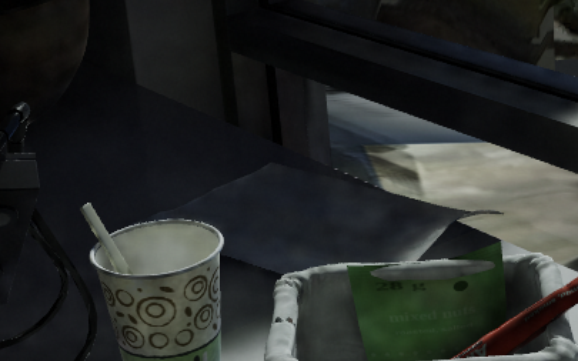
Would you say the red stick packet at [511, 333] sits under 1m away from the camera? Yes.
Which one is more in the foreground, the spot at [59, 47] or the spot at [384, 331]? The spot at [384, 331].
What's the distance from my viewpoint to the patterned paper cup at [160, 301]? About 0.881m.
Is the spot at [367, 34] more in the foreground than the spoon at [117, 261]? No.
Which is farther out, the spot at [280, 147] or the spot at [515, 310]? The spot at [280, 147].
